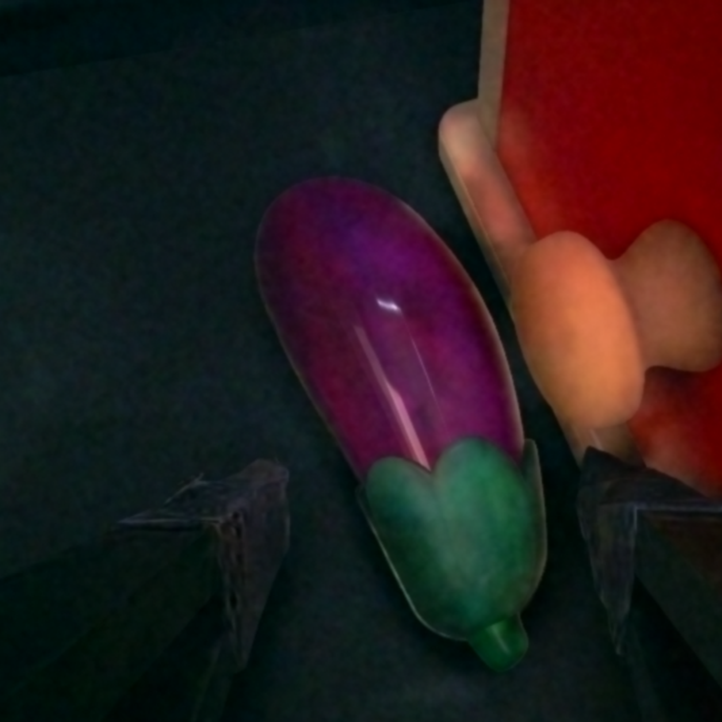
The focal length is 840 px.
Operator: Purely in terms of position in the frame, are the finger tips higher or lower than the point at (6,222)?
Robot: Lower.
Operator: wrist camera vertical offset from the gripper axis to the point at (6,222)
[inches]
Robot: Up 0.8 inches.
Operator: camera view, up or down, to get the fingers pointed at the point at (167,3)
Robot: Up.
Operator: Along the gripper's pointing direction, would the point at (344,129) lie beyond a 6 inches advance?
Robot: No.
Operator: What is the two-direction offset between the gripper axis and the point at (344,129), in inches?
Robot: Left 0.8 inches, up 1.3 inches.
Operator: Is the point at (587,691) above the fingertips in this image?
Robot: No.
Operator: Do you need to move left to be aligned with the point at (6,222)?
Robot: Yes.
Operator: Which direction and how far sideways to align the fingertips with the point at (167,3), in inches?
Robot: Left 2.5 inches.
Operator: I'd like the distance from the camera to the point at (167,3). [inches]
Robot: Approx. 7.7 inches.
